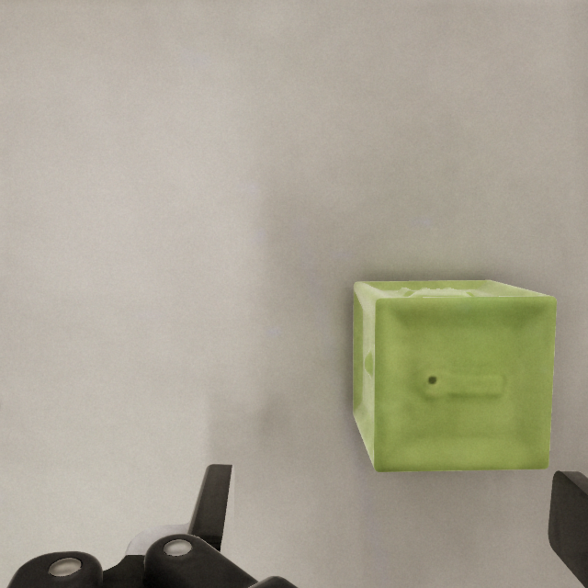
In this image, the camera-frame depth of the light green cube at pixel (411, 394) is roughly 175 mm.
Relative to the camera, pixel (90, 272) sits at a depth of 219 mm.
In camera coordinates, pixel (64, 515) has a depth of 231 mm.
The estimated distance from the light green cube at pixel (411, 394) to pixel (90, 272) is 128 mm.
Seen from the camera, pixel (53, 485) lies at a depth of 229 mm.
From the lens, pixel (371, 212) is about 219 mm away.
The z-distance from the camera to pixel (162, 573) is 97 mm.
